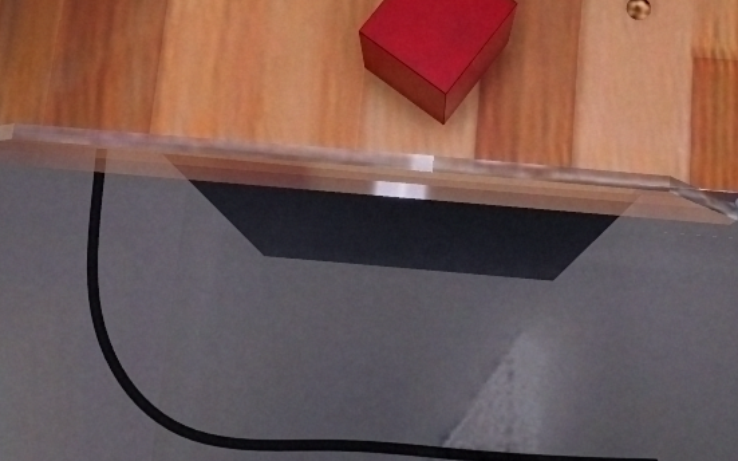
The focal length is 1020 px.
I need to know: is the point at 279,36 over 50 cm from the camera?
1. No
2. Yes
1.

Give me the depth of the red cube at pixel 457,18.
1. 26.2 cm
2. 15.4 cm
1.

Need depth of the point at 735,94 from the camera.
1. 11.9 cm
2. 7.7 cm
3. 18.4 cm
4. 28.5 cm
4.

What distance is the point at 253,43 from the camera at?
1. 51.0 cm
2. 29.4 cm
2.

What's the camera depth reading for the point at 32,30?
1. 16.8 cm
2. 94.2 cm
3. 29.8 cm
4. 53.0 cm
3.

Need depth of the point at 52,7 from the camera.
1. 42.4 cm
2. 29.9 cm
2.

